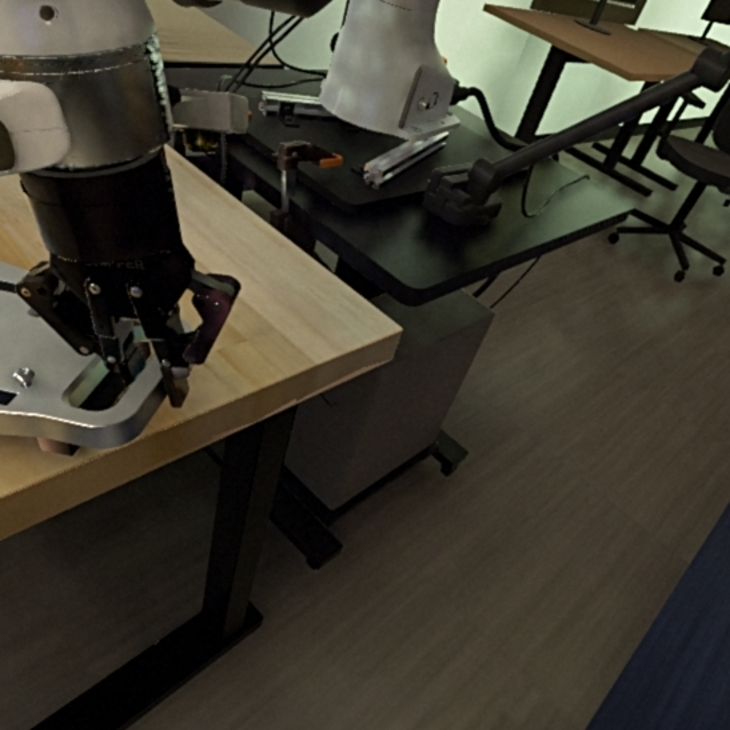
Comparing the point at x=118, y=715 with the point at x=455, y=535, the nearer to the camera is the point at x=118, y=715.
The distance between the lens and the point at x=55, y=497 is 0.41 meters.
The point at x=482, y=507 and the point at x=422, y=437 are 0.28 meters apart.
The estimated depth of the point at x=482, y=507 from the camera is 1.46 meters.
